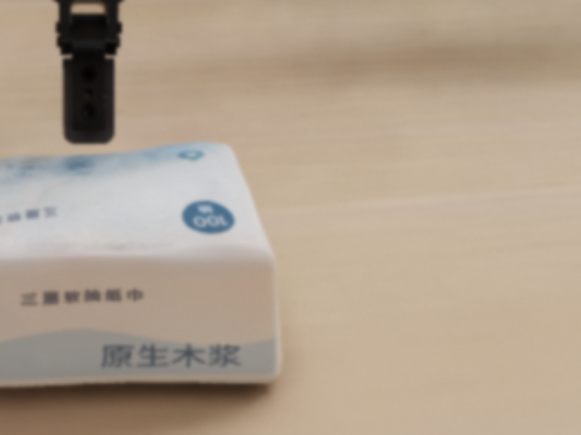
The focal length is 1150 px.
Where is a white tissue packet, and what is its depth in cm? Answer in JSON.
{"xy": [11, 240], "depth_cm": 44.0}
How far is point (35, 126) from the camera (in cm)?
66.1
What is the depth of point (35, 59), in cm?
73.5
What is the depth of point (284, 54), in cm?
76.5
